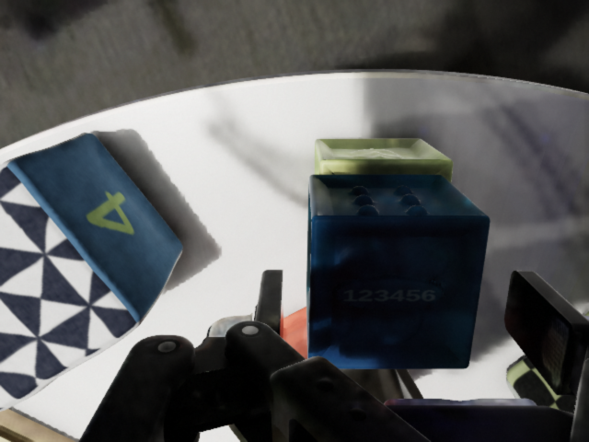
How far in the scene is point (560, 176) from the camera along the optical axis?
0.827 ft

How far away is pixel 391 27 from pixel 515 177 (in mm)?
752

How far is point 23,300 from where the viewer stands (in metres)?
0.185

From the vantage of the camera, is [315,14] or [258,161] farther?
[315,14]

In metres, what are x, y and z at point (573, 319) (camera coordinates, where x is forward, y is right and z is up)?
(0.127, 0.073, -0.026)

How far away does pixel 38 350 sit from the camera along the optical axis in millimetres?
193

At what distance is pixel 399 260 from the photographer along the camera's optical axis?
0.504 feet

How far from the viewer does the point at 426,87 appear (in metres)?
0.238

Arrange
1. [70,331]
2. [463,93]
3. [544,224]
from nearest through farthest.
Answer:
1. [70,331]
2. [463,93]
3. [544,224]

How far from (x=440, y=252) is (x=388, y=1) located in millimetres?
869

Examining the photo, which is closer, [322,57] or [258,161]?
[258,161]

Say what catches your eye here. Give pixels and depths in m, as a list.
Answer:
- blue cube (363,281): 0.155 m

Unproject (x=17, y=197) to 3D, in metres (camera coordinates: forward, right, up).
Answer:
(0.173, -0.098, 0.008)

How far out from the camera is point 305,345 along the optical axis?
24.6 cm

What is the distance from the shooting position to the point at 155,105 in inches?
9.49

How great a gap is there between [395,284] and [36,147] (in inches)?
7.69

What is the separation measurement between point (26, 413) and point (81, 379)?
4.5cm

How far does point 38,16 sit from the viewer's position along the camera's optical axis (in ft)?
3.000
